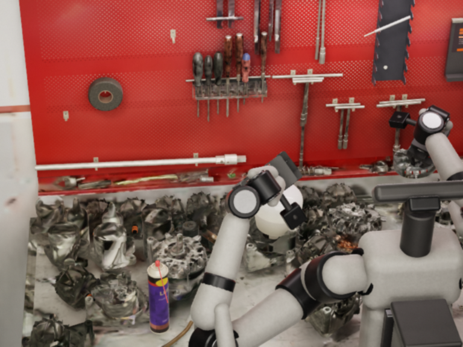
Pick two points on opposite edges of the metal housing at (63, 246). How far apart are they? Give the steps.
Real span ≈ 12.0 cm
Endpoints: (44, 250), (89, 241)
Span in the image = √((89 - 44)² + (250 - 241)²) = 46 px
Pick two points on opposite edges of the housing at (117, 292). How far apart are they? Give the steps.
Real span ≈ 13.7 cm
Endpoints: (117, 270), (117, 327)
Span in the image = 327 - 270 = 57 px
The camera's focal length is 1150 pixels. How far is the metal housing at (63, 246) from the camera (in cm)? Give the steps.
Distance = focal length × real span / span in the image = 1150 × 12.0 / 46 = 300.0 cm
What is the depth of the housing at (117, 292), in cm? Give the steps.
Distance = focal length × real span / span in the image = 1150 × 13.7 / 57 = 276.4 cm
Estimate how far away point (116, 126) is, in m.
2.913
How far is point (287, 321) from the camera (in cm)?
226.4
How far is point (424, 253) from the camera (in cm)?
219.3
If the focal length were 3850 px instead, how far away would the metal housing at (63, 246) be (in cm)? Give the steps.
Distance = focal length × real span / span in the image = 3850 × 12.0 / 46 = 1004.3 cm
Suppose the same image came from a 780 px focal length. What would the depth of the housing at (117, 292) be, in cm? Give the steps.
Distance = focal length × real span / span in the image = 780 × 13.7 / 57 = 187.5 cm
